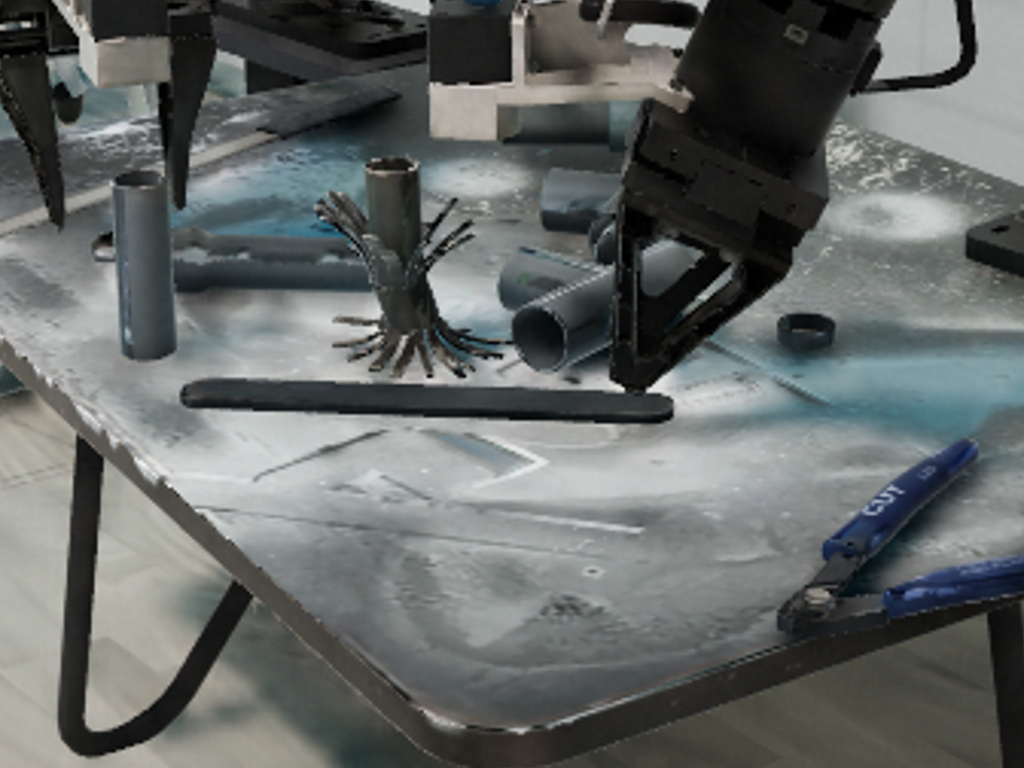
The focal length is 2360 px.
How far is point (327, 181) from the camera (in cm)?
111.4
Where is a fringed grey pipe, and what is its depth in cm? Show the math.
Position in the image: (388, 187)
Endpoints: (366, 165), (432, 377)
Span in the image = √((432 − 366)² + (377 − 165)²) = 222 px
True span ≈ 8.3 cm
Distance = focal length × true span ÷ span in the image = 2360 × 8.3 ÷ 222 = 88.2 cm
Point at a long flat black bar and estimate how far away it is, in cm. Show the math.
Position in the image: (416, 406)
Endpoints: (180, 392), (673, 409)
Span in the image = √((673 − 180)² + (409 − 392)²) = 493 px
True span ≈ 18.0 cm
Distance = focal length × true span ÷ span in the image = 2360 × 18.0 ÷ 493 = 86.2 cm
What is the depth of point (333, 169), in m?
1.132
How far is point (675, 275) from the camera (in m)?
0.926
